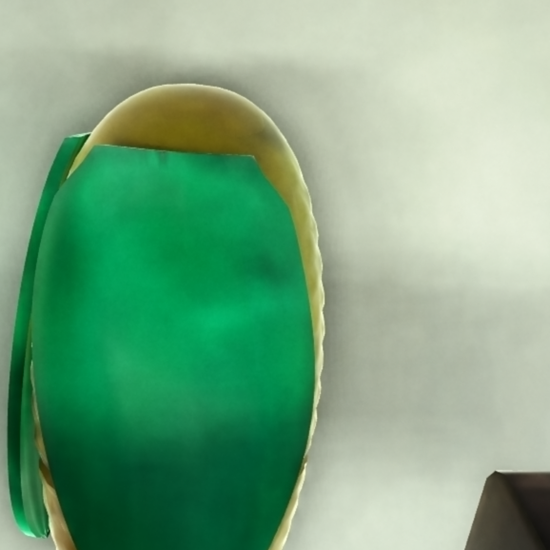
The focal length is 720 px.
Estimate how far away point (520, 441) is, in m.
0.12
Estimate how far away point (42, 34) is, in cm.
10.7
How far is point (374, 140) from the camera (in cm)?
10.7
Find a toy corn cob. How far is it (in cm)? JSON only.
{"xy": [114, 310], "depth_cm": 7.5}
